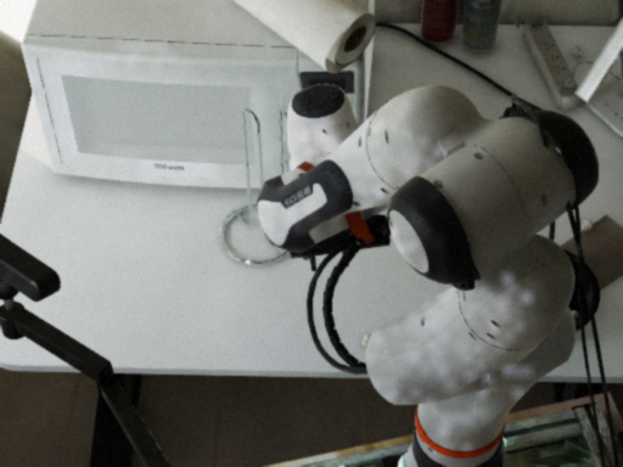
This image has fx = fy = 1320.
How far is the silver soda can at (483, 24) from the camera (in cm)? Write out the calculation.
Real size ≈ 6.4 cm
Opposite edges: (463, 23), (498, 26)
Apparent size = √((498 - 463)² + (26 - 23)²) = 35 px
Depth = focal length · real size / apparent size = 1320 · 6.4 / 35 = 241.4 cm
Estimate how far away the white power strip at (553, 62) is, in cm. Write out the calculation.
Real size ≈ 4.7 cm
Opposite edges: (540, 69), (563, 58)
Apparent size = √((563 - 540)² + (69 - 58)²) = 25 px
Depth = focal length · real size / apparent size = 1320 · 4.7 / 25 = 248.2 cm
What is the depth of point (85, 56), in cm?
202.4
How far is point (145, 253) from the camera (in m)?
2.16
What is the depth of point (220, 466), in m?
2.76
